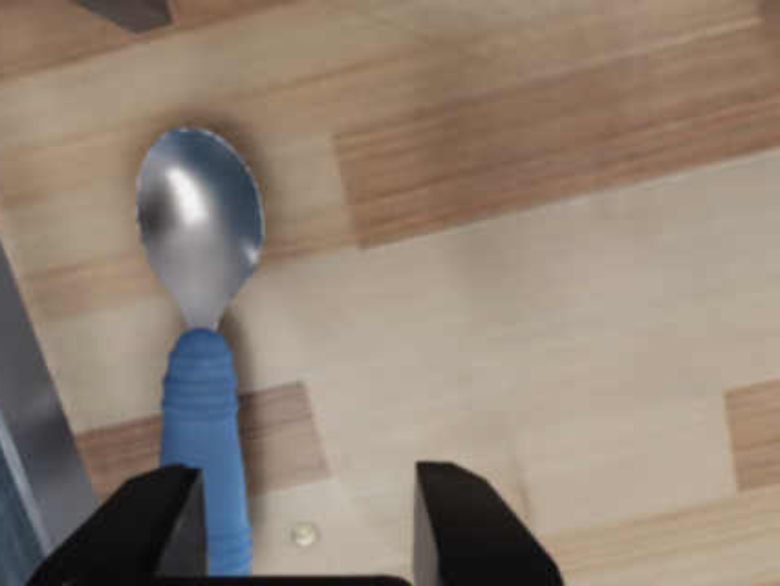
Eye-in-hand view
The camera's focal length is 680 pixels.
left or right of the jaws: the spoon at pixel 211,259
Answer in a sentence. The answer is left.
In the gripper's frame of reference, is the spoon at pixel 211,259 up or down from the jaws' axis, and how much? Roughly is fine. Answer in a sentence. Shift 4 cm up.
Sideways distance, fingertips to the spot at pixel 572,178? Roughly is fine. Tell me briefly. Estimate: 6 cm to the right.
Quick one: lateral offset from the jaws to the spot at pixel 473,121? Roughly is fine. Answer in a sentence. It's 3 cm to the right.
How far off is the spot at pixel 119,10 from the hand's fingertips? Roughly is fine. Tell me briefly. Something like 11 cm.
